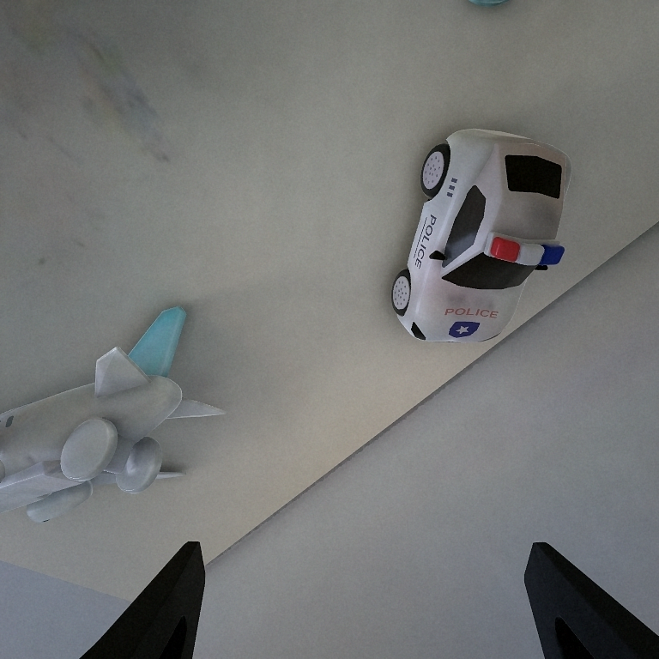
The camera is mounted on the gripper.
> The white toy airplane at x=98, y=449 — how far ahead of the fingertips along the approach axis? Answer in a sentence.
Looking down the gripper's axis, the fingertips are behind the white toy airplane by 107 millimetres.
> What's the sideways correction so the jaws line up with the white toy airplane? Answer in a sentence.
To be in line with the white toy airplane, the fingertips should slide 129 millimetres to the left.
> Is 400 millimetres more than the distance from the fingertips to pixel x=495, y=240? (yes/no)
yes
